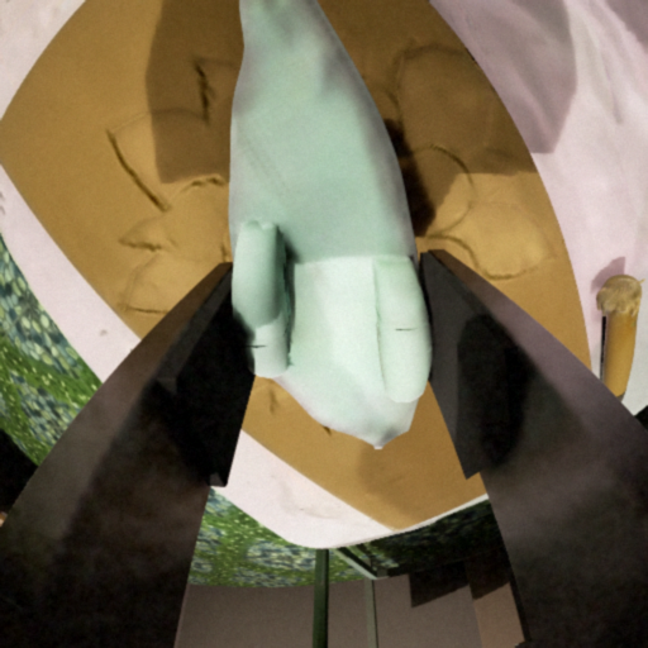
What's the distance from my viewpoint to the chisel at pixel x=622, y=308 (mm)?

112mm.

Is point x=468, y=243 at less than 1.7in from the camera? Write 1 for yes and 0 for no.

0

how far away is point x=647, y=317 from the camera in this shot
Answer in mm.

141mm.

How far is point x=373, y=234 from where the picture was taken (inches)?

2.4in.

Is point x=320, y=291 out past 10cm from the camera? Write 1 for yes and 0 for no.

0

